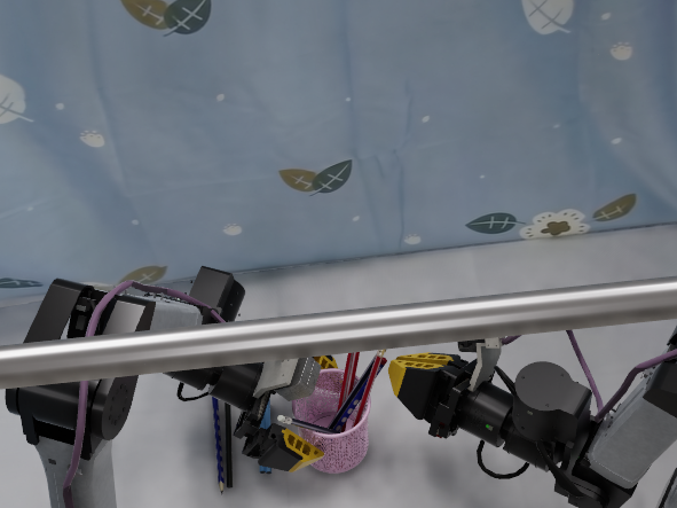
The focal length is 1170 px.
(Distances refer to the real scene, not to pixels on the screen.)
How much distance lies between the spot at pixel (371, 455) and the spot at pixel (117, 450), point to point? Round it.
1 foot
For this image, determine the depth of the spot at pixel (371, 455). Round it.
5 feet
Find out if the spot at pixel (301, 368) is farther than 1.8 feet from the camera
yes
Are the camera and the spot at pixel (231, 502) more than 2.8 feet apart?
yes
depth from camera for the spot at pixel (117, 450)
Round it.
5 feet
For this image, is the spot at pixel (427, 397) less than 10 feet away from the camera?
yes
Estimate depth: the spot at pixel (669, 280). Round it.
2 feet
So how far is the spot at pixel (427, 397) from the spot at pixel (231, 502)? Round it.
1 foot
